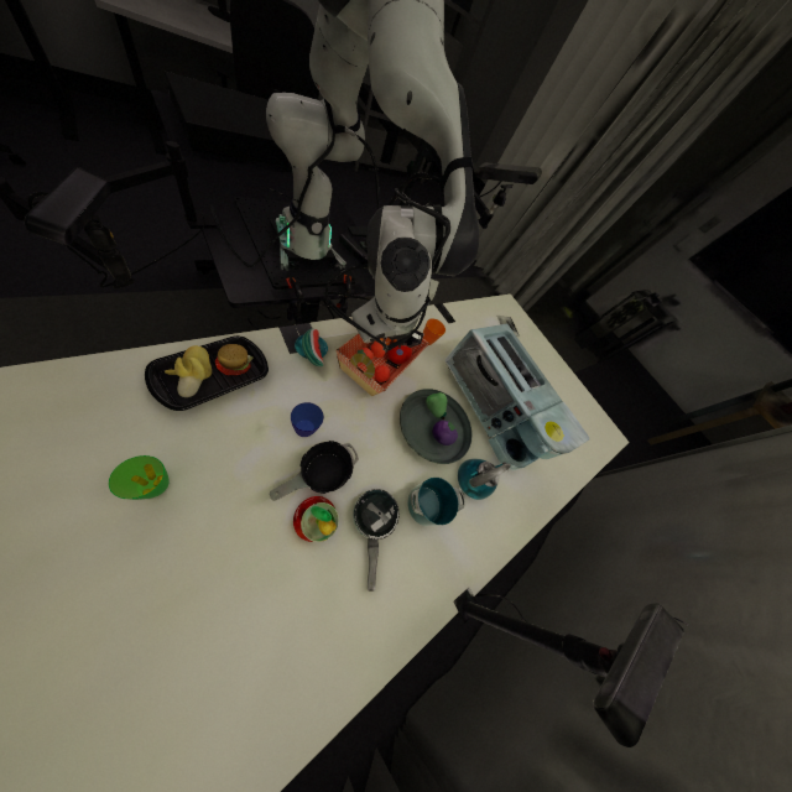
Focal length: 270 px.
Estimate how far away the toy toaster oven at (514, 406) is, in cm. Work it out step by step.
Physical size: about 44.1 cm
Edge pixels: (465, 336), (550, 458)
Size in the image = sqrt((550 - 465)^2 + (458 - 336)^2) = 149 px
Distance = focal length * physical size / size in the image = 270 * 44.1 / 149 = 79.9 cm
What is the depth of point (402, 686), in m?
1.142
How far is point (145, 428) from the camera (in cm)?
59.7
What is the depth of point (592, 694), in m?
0.791
